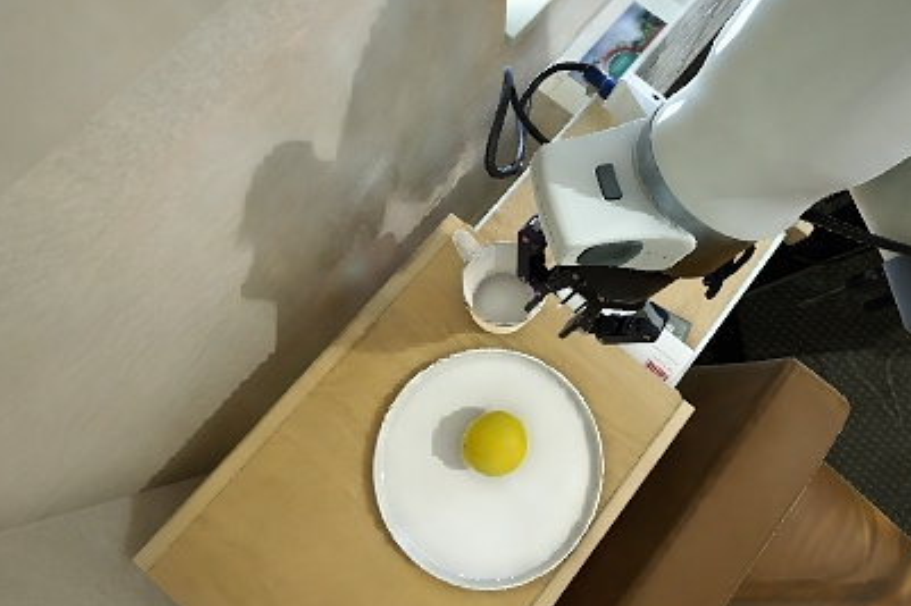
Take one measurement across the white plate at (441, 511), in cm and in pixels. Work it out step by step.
Actual size ≈ 27.2 cm
Edge pixels: (488, 349), (488, 589)
Size in the image = 589 - 349 = 240 px
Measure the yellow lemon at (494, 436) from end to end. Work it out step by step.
Actual size ≈ 6.8 cm
Edge pixels: (494, 411), (494, 476)
Size in the image = 476 - 411 = 65 px
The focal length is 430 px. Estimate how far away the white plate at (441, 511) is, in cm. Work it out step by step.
Distance from the camera = focal length × actual size / size in the image = 430 × 27.2 / 240 = 48.7 cm
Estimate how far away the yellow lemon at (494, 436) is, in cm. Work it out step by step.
Distance from the camera = focal length × actual size / size in the image = 430 × 6.8 / 65 = 45.0 cm
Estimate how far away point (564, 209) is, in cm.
21.3
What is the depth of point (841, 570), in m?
0.75
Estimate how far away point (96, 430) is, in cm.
45.6
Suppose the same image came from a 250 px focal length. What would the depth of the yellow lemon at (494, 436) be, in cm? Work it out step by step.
Distance from the camera = focal length × actual size / size in the image = 250 × 6.8 / 65 = 26.2 cm
